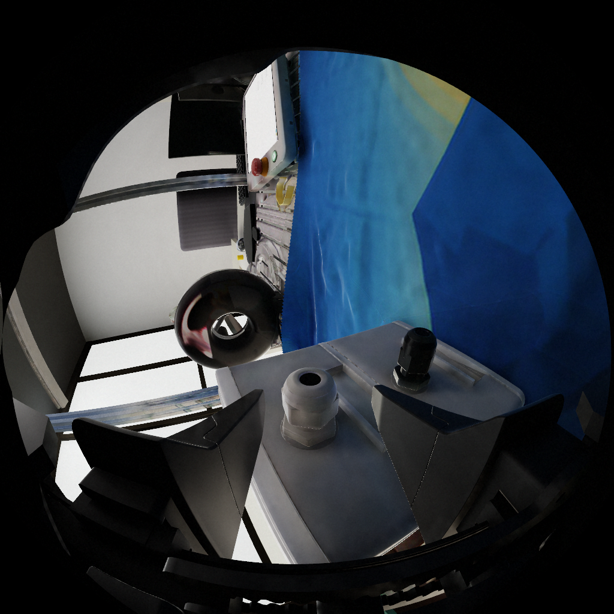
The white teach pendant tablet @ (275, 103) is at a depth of 33.9 cm.
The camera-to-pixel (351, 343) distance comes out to 21.9 cm.
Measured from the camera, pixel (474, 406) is 13.3 cm away.
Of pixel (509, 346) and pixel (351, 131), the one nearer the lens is pixel (509, 346).
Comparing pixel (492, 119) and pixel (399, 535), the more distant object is pixel (492, 119).
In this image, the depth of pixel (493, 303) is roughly 15.8 cm.
